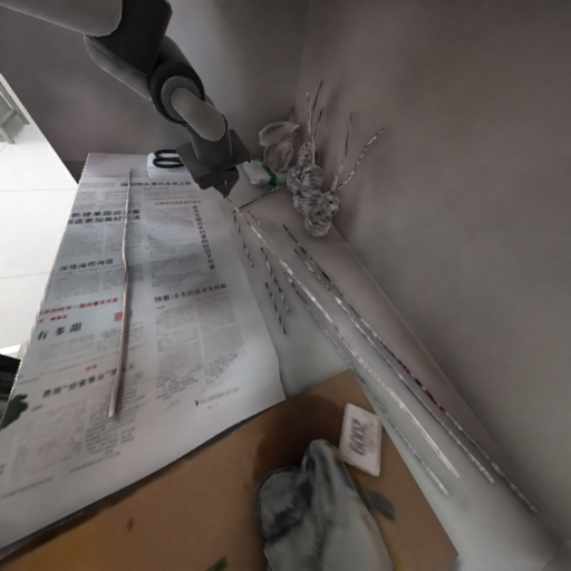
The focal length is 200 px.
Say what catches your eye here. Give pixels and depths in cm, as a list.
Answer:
- woven gourd (303, 196): 44.5 cm
- curled brownish wrapper (282, 151): 50.8 cm
- rolled paper strip (369, 369): 23.2 cm
- small white label (360, 434): 23.0 cm
- newspaper (176, 392): 23.9 cm
- white rounded rectangular box (177, 172): 47.4 cm

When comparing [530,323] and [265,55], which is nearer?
[530,323]

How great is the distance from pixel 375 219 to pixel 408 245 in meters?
0.083

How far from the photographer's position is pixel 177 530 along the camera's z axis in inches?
6.72

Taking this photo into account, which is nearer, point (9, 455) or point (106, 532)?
point (106, 532)

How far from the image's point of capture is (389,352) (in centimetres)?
31.8

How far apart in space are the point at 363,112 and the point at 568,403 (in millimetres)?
470

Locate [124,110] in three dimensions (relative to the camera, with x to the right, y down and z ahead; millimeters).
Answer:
(-364, -394, 451)

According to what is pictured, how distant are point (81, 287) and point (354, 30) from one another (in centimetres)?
59.3

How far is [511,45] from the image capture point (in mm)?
187

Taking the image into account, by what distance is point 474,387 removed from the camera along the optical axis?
11.01 inches

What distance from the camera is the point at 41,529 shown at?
0.563ft

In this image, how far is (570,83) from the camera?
0.164 metres

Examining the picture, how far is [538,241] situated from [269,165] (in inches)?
21.55

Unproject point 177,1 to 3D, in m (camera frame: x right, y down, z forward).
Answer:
(-0.194, -0.512, 0.360)

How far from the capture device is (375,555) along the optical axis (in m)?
0.167

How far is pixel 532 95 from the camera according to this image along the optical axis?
18.2cm

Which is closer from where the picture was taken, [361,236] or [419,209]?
[419,209]
